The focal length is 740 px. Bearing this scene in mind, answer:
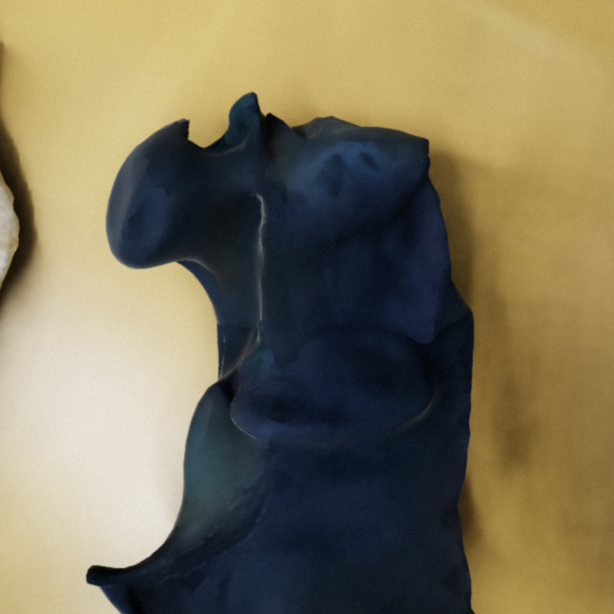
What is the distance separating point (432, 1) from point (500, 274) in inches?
4.57

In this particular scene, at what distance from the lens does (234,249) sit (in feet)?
0.831

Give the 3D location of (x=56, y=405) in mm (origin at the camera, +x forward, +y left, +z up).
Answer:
(297, 98, -38)

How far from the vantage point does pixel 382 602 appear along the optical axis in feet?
0.781

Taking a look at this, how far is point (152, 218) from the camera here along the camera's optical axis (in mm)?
223

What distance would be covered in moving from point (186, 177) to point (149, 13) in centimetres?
11.2

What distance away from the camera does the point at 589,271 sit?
0.958 feet

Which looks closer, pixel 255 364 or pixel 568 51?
pixel 255 364

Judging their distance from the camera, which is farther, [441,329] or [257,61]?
[257,61]

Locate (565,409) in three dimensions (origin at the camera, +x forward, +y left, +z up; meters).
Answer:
(0.292, -0.103, -0.041)

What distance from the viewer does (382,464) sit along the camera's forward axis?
23.8cm

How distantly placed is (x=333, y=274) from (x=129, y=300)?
10.3cm

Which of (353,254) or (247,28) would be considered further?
(247,28)

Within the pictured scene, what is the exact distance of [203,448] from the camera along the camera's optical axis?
23.5 centimetres

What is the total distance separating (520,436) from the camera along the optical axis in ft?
0.958

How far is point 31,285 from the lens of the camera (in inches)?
11.74
